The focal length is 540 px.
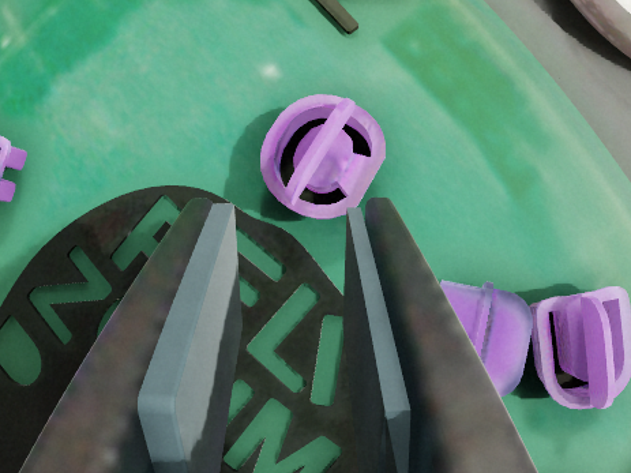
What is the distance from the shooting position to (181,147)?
139 millimetres

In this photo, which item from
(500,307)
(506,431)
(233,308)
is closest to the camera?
(506,431)

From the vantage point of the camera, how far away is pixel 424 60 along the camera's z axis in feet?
0.44

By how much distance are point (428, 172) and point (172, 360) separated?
0.10 m

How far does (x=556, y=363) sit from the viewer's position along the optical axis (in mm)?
125

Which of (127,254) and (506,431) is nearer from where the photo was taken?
(506,431)

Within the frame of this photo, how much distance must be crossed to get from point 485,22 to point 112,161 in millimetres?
108

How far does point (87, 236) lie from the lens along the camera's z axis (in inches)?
5.42

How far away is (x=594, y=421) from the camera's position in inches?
4.94

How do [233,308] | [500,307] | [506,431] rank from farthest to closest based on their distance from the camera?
[500,307]
[233,308]
[506,431]

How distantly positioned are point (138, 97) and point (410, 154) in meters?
0.07

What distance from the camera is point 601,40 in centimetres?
13.4

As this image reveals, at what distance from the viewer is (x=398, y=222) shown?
0.225ft

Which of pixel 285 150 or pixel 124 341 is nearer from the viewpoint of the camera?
pixel 124 341

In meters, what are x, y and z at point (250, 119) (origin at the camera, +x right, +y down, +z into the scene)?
(-0.017, -0.031, 0.138)

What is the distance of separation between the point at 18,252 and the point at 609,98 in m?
0.17

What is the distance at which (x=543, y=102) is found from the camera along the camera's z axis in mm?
132

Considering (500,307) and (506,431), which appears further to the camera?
(500,307)

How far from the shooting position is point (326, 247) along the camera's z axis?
134 mm

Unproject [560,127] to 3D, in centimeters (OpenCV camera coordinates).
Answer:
(6.4, -3.0, 13.1)

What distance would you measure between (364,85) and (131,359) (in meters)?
0.11

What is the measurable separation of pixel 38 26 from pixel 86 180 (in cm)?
5.6

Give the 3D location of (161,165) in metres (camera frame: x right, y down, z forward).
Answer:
(-0.041, -0.019, 0.139)
